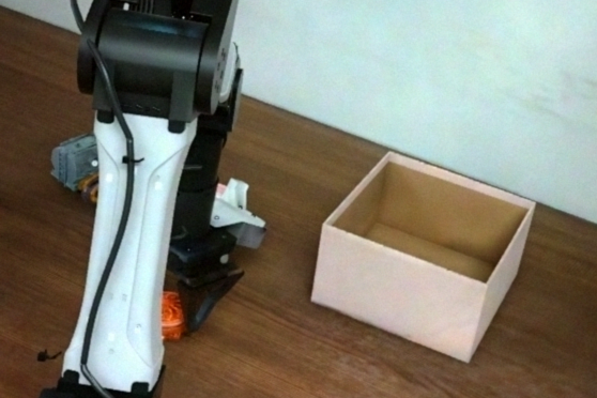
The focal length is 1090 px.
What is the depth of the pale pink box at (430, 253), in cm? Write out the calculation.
Physical size ≈ 21.7 cm
Edges: (330, 215), (510, 285)
Apparent size = √((510 - 330)² + (285 - 215)²) = 193 px
Depth = focal length · physical size / apparent size = 1090 · 21.7 / 193 = 122.6 cm
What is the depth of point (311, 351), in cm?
111.5
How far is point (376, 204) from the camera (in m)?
1.302
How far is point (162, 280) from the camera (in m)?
0.779
